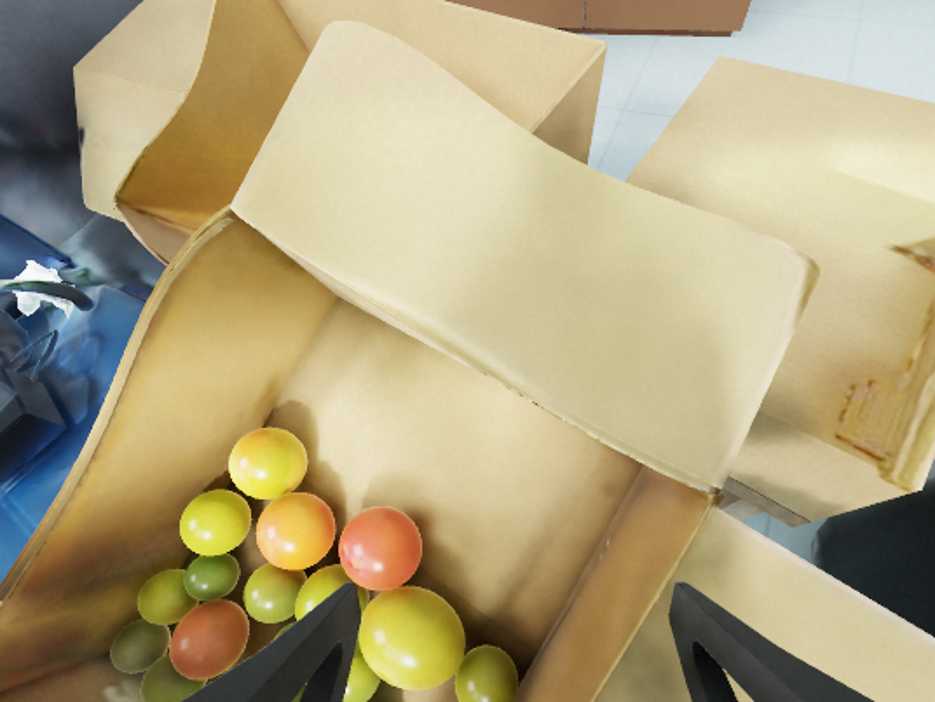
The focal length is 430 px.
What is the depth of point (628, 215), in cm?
20.8
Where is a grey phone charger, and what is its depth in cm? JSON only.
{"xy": [14, 407], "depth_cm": 49.1}
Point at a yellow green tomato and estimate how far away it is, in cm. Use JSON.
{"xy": [419, 646], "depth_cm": 23.6}
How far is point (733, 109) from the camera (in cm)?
45.5
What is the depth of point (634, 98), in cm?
135.3
